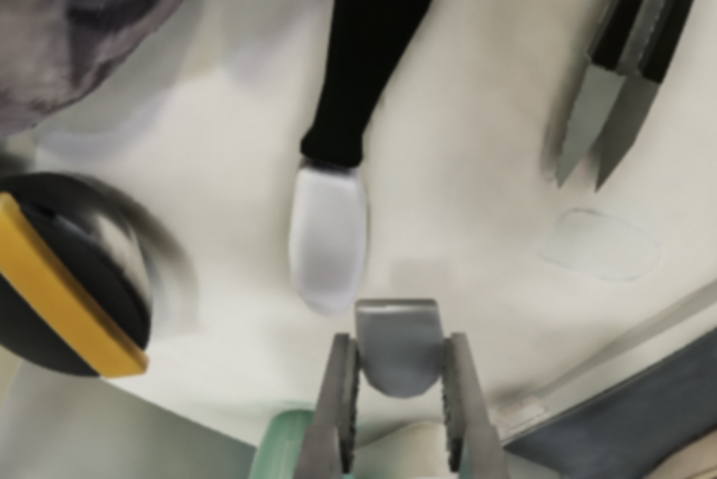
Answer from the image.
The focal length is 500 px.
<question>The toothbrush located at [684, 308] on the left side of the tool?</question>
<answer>no</answer>
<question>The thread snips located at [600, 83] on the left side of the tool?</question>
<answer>no</answer>
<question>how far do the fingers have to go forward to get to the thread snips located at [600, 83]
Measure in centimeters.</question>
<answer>2.8</answer>
